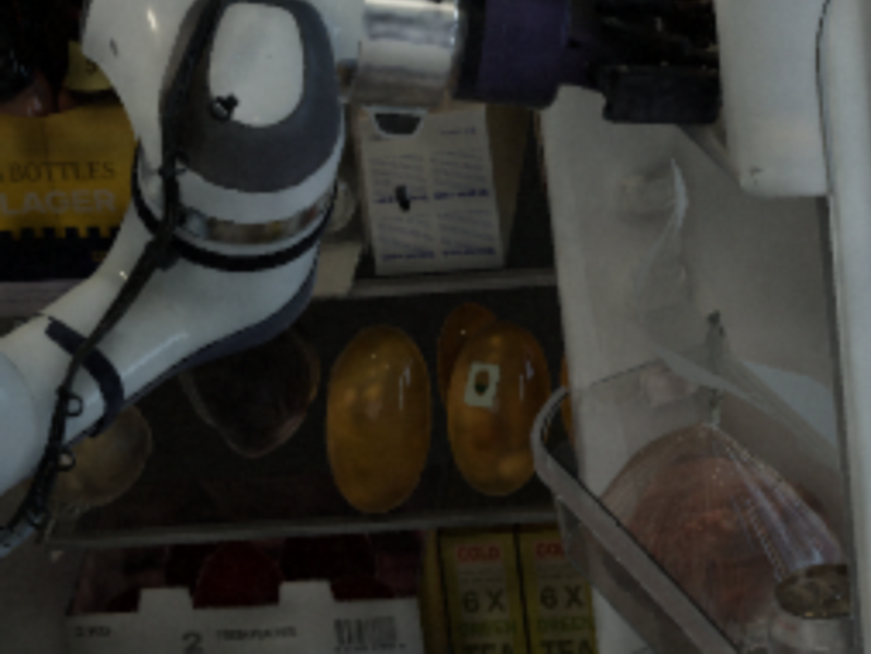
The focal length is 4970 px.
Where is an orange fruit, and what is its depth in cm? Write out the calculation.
Location: (500, 401)
Endpoints: (499, 320), (499, 494)
Span in the image = 494 - 320 = 174 px
Physical span ≈ 11.5 cm
Distance = focal length × physical span / span in the image = 4970 × 11.5 / 174 = 328.5 cm
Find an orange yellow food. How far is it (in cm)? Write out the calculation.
Location: (394, 418)
Endpoints: (378, 323), (378, 512)
Span in the image = 512 - 323 = 189 px
Physical span ≈ 12.5 cm
Distance = focal length × physical span / span in the image = 4970 × 12.5 / 189 = 328.7 cm
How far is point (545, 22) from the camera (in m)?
2.457
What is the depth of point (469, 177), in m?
3.129
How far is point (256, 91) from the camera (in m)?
2.369
